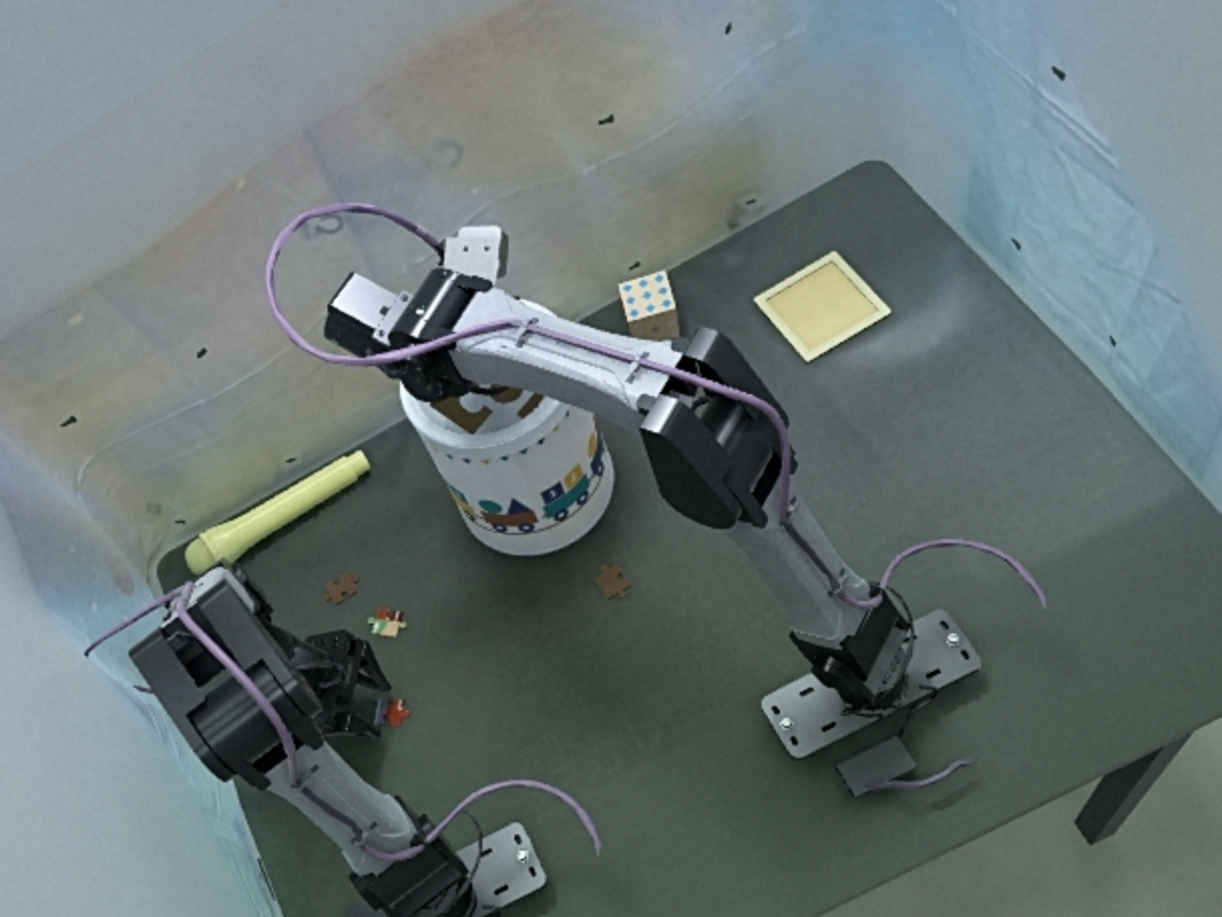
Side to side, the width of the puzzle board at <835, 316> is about 0.1 m.
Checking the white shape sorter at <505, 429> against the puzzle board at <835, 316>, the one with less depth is the white shape sorter.
